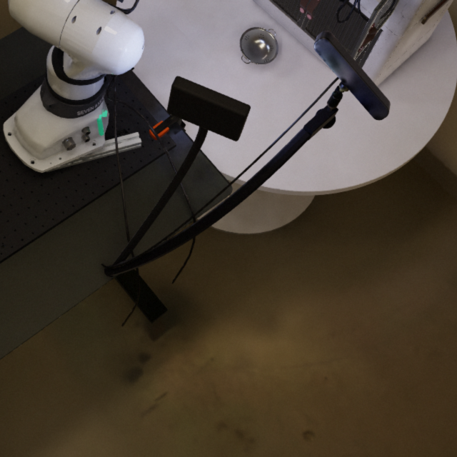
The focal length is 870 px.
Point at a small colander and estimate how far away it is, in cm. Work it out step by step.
Pixel: (255, 49)
Opposite edges: (239, 46), (278, 46)
Apparent size = 278 − 239 = 39 px
Actual size ≈ 10.0 cm
Distance = focal length × actual size / apparent size = 870 × 10.0 / 39 = 223.1 cm
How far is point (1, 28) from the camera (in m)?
3.01
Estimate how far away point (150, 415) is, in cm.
257.7
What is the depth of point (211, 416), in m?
2.60
